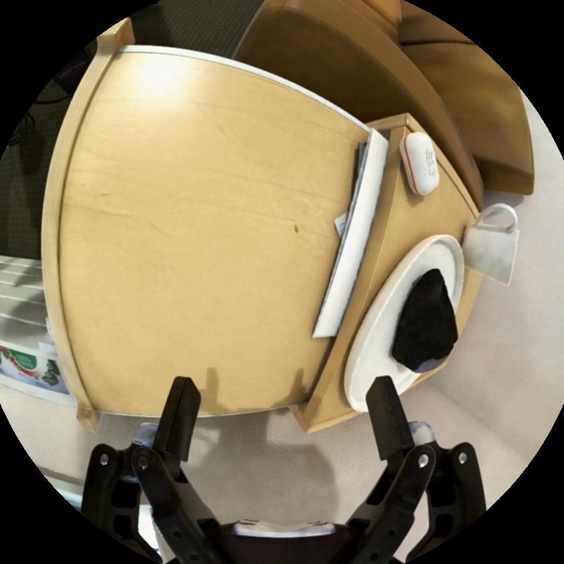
From the viewpoint of this photo, the white mug at [485, 251] is 0.208 meters away.
Pixel [236, 501] lies at roughly 0.174 meters from the camera.
Taking depth into account, pixel [305, 398] and the white earbud case at [424, 161] are 0.302 meters apart.
Looking through the camera, the white earbud case at [424, 161] is about 0.133 meters away.
